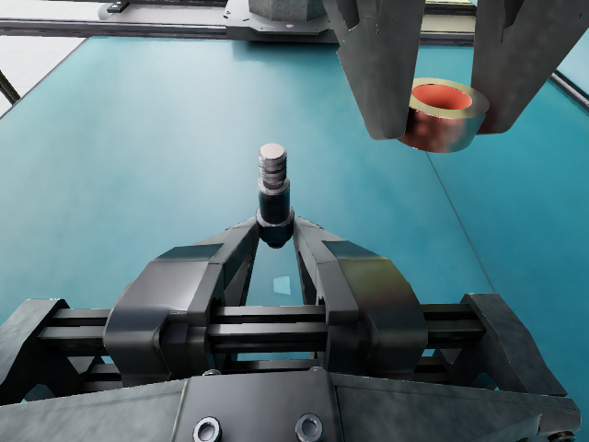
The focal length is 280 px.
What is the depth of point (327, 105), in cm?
35.2
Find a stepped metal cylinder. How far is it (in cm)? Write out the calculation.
Position in the image: (276, 184)
Edge pixels: (258, 196), (289, 196)
Size in the image = 289 - 258 = 31 px
Actual size ≈ 1.4 cm
Distance from the camera = focal length * actual size / size in the image = 280 * 1.4 / 31 = 12.6 cm
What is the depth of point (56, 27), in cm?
44.7
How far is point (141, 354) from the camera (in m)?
0.076
